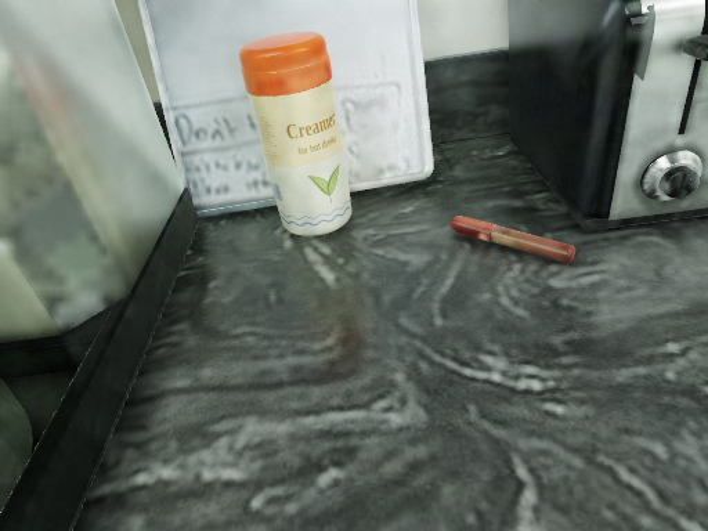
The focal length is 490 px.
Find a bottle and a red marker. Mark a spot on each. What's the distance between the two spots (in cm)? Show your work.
Bottle: pixel (297, 154), depth ≈ 42.2 cm
Red marker: pixel (499, 235), depth ≈ 41.4 cm
Gap in the image plane ≈ 18.6 cm
Depth gap = 42.2 - 41.4 = 0.8 cm
Distance = √(gap in the image plane² + depth gap²) = √(18.6² + 0.8²) = 18.6 cm
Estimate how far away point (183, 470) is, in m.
0.283
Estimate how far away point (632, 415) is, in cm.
27.3
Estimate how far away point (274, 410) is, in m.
0.310
